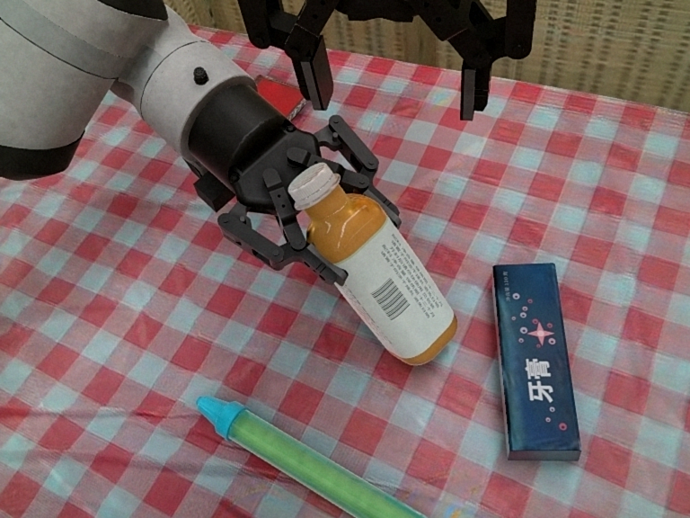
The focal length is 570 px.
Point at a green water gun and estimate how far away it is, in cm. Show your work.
Location: (322, 473)
Opposite edges: (298, 481), (316, 451)
Apparent span = sqrt((316 - 298)^2 + (481 - 451)^2) = 35 px
Physical span: about 2.7 cm
Distance from the camera = focal length * physical span / apparent span = 570 * 2.7 / 35 = 44.0 cm
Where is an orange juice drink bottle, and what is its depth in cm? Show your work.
Location: (355, 246)
Opposite edges: (343, 295), (409, 247)
Apparent span = sqrt((409 - 343)^2 + (295 - 247)^2) = 82 px
Physical span: about 6.6 cm
Distance from the camera = focal length * physical span / apparent span = 570 * 6.6 / 82 = 45.9 cm
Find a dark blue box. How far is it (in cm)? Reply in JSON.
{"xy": [552, 438], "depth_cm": 42.6}
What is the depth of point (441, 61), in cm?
104.3
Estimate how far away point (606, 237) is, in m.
0.552
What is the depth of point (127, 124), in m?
0.745
